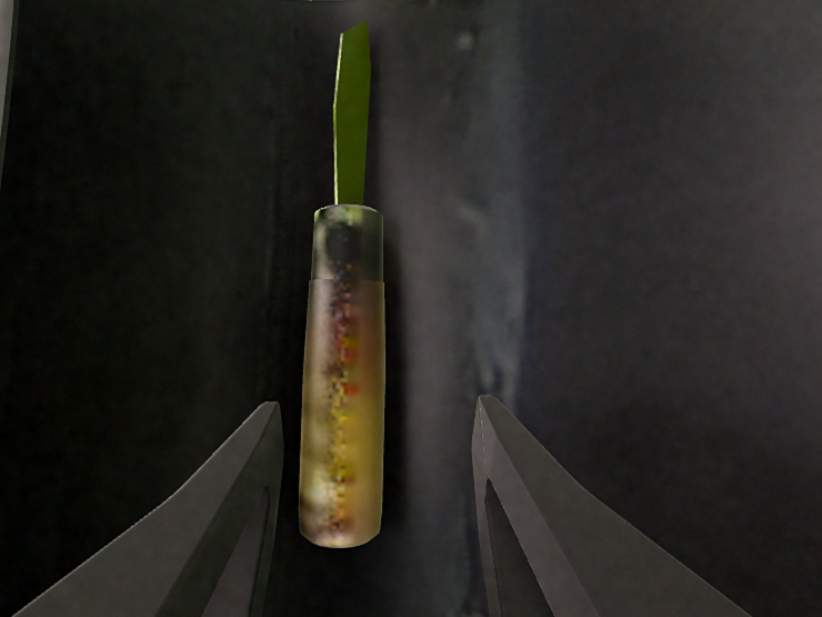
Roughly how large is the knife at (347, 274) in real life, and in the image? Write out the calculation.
Physical size ~ 16.4 cm
Opposite edges: (338, 548), (356, 25)
Size in the image = sqrt((356 - 338)**2 + (548 - 25)**2) = 523 px
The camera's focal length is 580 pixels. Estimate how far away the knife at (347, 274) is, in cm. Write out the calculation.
Depth = focal length * physical size / size in the image = 580 * 16.4 / 523 = 18.2 cm
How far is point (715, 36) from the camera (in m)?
0.13
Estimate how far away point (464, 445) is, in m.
0.18
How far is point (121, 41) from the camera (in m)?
0.17
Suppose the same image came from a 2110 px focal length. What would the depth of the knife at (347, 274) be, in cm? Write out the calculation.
Depth = focal length * physical size / size in the image = 2110 * 16.4 / 523 = 66.2 cm
